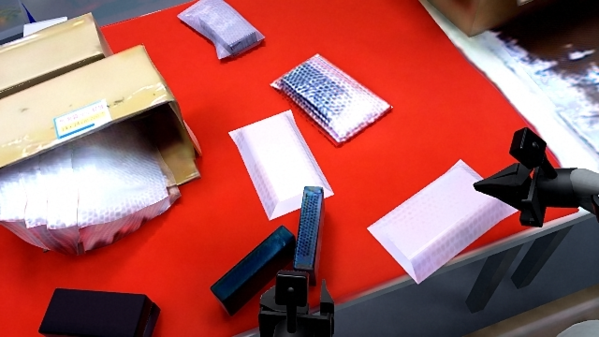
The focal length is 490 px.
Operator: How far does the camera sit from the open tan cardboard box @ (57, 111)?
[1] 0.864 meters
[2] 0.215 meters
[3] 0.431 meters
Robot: [1]
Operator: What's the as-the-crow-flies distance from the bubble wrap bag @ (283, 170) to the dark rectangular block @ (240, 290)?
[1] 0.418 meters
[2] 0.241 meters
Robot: [2]
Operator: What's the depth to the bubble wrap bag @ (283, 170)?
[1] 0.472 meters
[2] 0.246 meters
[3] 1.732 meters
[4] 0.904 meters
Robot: [4]
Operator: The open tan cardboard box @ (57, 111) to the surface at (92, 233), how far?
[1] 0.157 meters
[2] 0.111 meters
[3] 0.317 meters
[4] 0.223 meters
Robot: [4]
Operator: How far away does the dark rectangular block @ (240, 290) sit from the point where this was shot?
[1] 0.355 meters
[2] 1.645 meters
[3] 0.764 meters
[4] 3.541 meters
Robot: [3]
